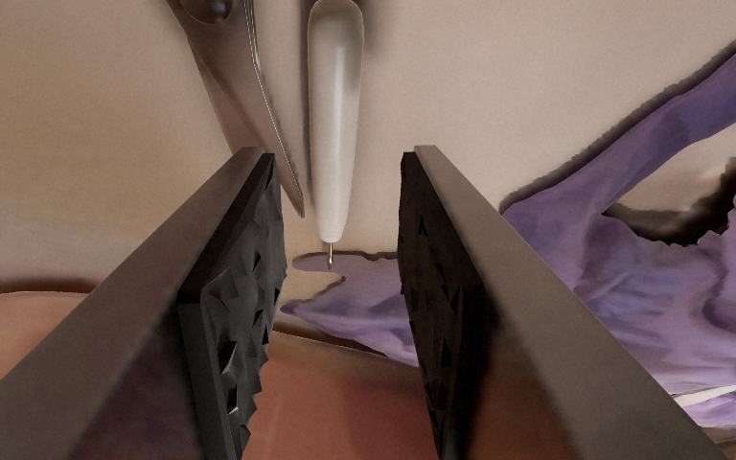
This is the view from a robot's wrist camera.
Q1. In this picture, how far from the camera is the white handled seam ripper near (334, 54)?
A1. The white handled seam ripper near (334, 54) sits about 8.0 centimetres away.

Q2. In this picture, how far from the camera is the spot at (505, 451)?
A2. The spot at (505, 451) sits about 3.3 centimetres away.

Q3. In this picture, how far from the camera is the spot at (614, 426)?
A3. The spot at (614, 426) sits about 2.4 centimetres away.

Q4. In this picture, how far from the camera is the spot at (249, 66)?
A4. The spot at (249, 66) sits about 8.6 centimetres away.

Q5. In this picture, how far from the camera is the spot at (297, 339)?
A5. The spot at (297, 339) sits about 18.2 centimetres away.

